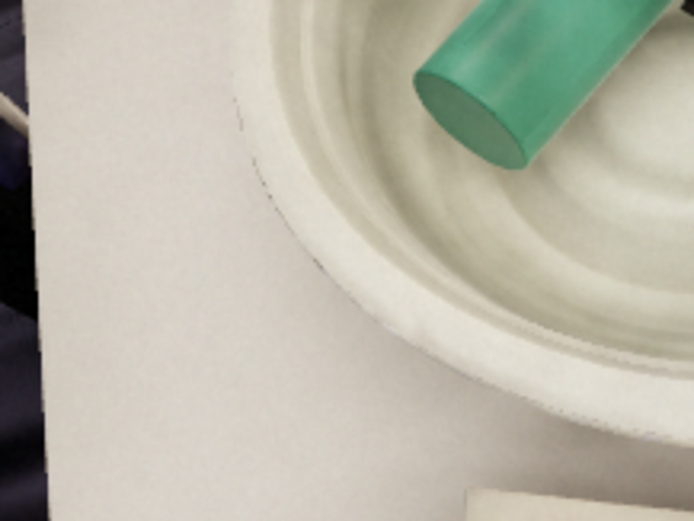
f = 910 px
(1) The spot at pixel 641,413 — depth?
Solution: 11.7 centimeters
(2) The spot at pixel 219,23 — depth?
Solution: 23.8 centimeters
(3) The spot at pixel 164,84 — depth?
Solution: 23.5 centimeters
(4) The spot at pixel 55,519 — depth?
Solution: 19.8 centimeters
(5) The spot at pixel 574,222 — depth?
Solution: 18.8 centimeters
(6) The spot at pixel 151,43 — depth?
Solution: 24.2 centimeters
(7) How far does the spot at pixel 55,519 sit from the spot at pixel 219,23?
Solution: 13.1 centimeters
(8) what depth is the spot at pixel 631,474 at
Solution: 17.3 centimeters
